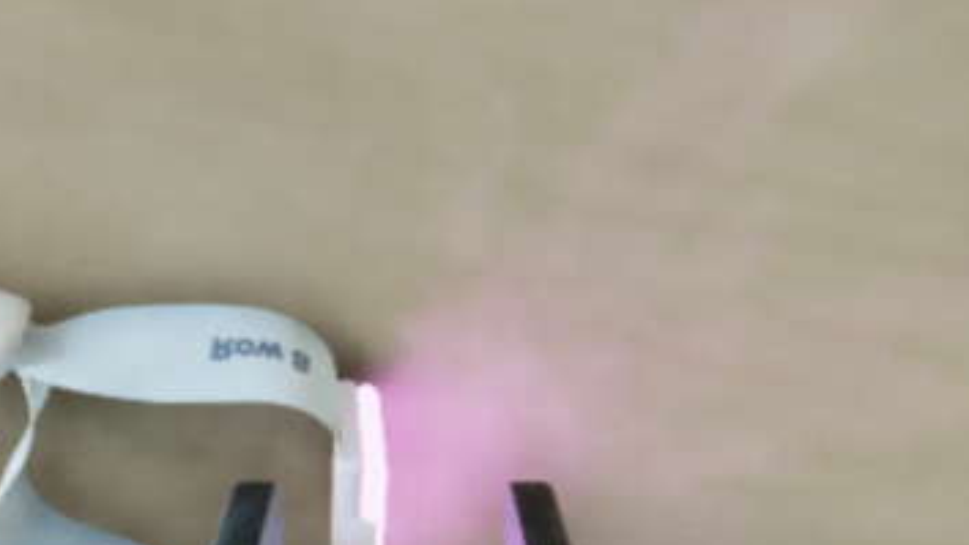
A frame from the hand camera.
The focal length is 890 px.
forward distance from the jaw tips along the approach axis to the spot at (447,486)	1.4 cm
